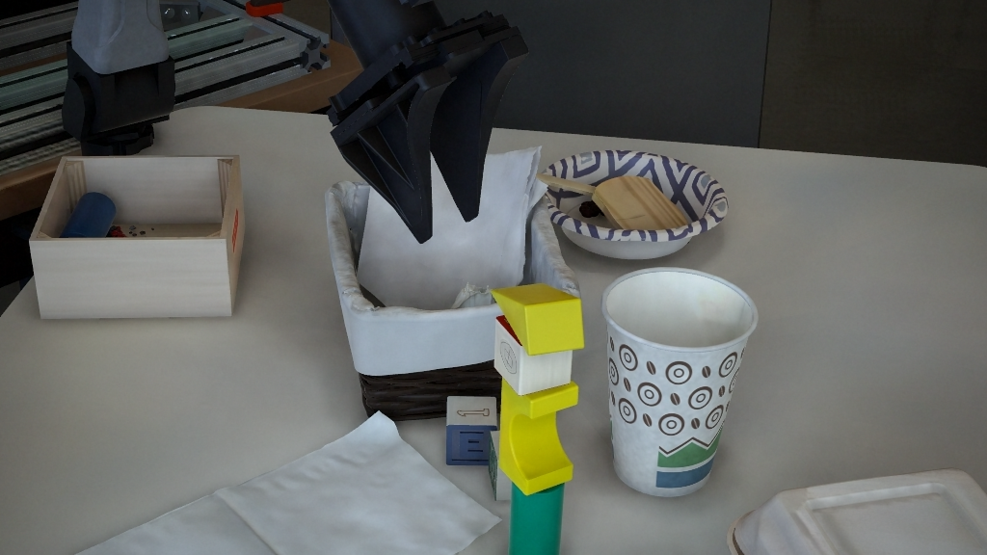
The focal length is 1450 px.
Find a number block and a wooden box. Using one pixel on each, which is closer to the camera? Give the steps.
Number block: pixel (466, 437), depth ~ 86.4 cm
Wooden box: pixel (169, 270), depth ~ 99.0 cm
Compare the depths: 86.4 < 99.0
Closer: number block
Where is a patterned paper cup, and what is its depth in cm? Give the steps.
Pixel: (676, 314)
Opposite edges: (625, 483), (692, 268)
Size in the image = sqrt((692 - 625)**2 + (483 - 268)**2) = 225 px
Physical size ~ 13.3 cm
Distance from the camera = focal length * physical size / size in the image = 1450 * 13.3 / 225 = 85.7 cm
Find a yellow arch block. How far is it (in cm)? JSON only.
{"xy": [522, 459], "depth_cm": 75.8}
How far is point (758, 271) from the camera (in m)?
1.092
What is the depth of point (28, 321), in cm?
100.1
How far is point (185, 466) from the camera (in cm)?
86.6
